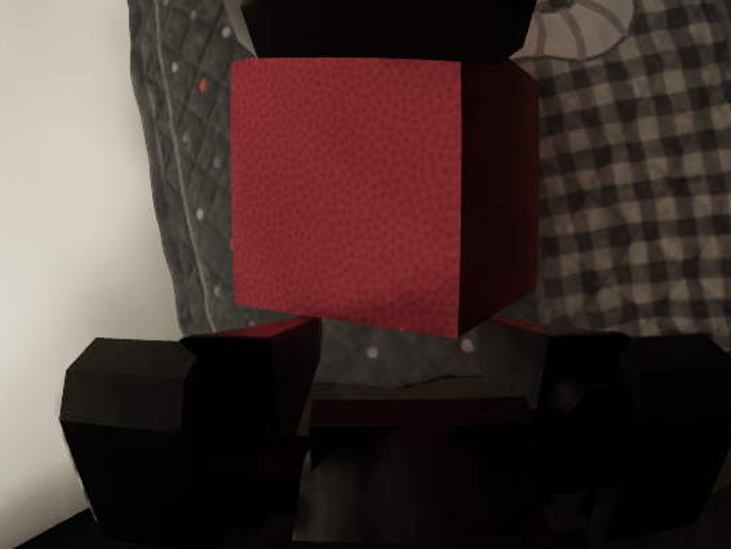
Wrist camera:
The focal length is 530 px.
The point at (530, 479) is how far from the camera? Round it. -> 4 inches
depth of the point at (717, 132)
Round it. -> 8 inches
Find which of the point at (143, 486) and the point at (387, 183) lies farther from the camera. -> the point at (387, 183)
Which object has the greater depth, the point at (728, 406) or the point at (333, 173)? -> the point at (333, 173)
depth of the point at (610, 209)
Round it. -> 10 inches
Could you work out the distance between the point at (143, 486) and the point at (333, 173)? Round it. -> 5 inches
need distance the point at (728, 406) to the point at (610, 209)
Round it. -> 6 inches
